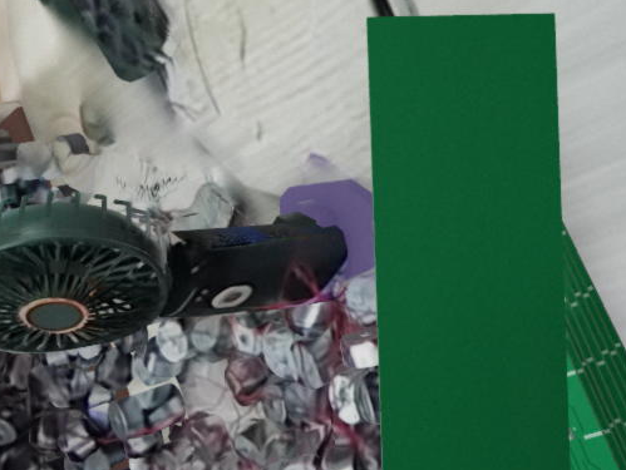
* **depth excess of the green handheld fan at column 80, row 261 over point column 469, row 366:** 24.3 centimeters
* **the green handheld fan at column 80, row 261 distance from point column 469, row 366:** 27.0 centimeters
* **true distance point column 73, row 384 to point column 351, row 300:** 24.6 centimeters
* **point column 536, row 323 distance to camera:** 18.1 centimeters
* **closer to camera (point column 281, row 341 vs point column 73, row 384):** Point column 281, row 341
